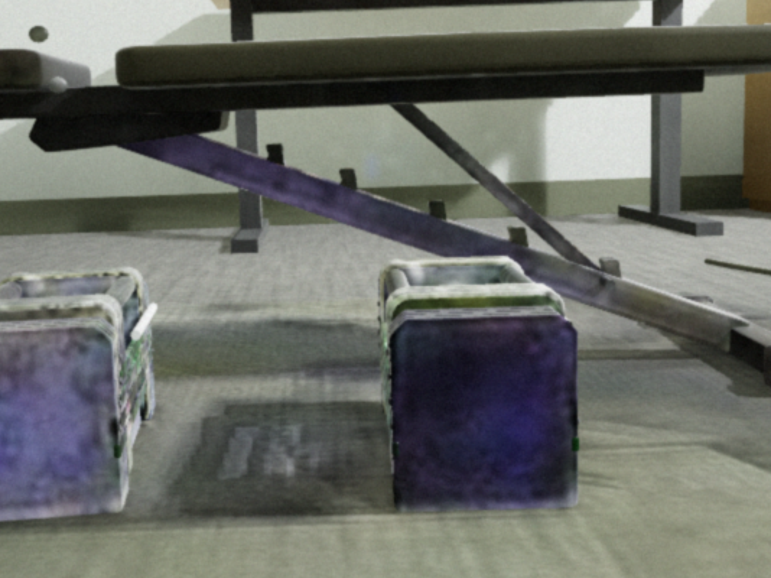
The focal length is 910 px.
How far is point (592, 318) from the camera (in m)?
1.396
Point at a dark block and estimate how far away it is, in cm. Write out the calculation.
Location: (510, 392)
Edge pixels: (381, 386), (577, 380)
Apparent size = √((577 - 381)² + (386 - 380)²) = 196 px
Actual size ≈ 15.6 cm
Depth = focal length × actual size / apparent size = 910 × 15.6 / 196 = 72.4 cm
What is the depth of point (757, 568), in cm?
60.1
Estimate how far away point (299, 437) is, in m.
0.896
